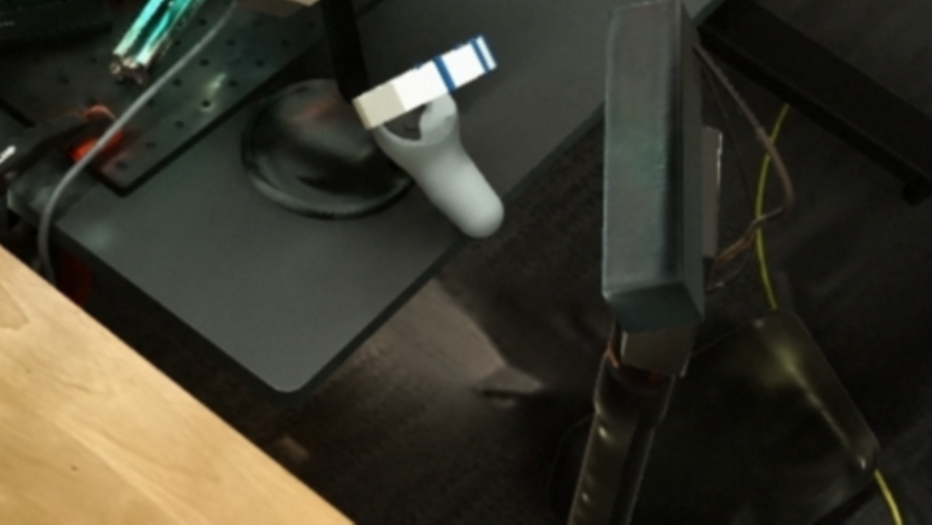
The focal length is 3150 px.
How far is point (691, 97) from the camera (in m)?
1.460
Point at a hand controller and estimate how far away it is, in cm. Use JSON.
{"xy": [415, 132], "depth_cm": 193.5}
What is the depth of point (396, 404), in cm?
282.7
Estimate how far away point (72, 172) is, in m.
1.955
